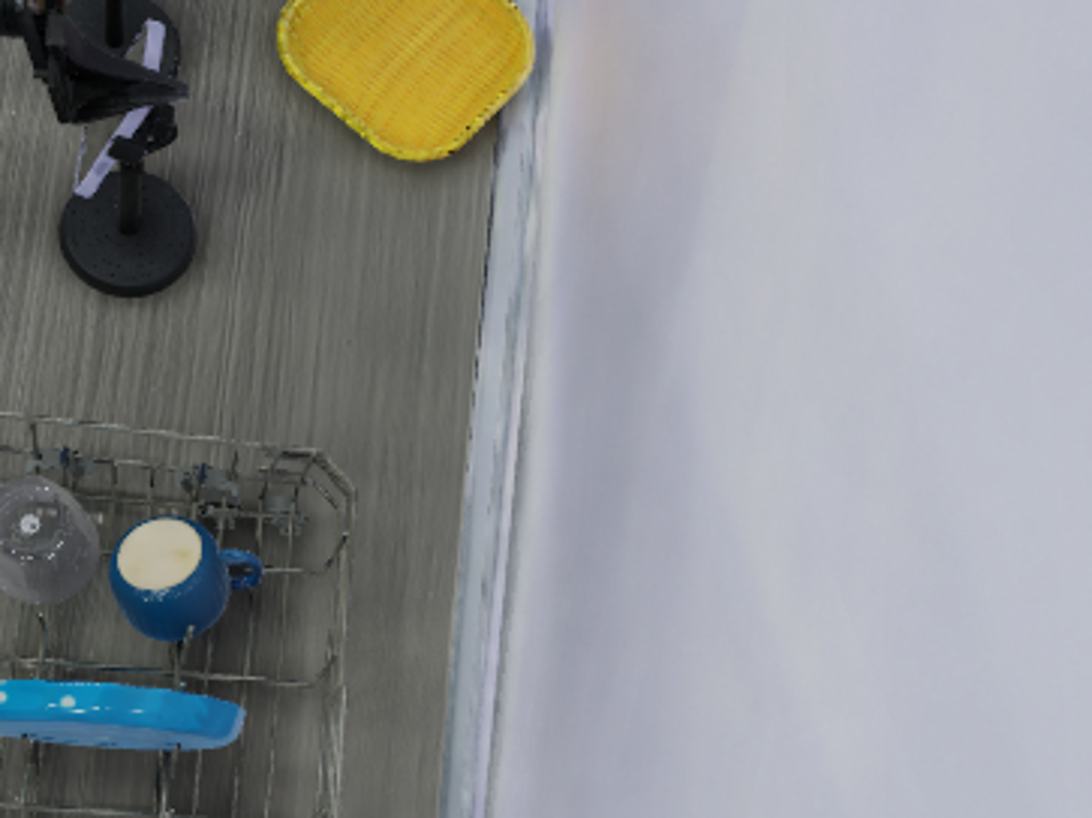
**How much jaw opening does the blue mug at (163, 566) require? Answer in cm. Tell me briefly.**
Something like 9 cm.

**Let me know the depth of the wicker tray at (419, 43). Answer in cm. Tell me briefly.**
It's 150 cm away.

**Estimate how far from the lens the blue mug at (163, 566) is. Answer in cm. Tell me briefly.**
Maybe 120 cm.

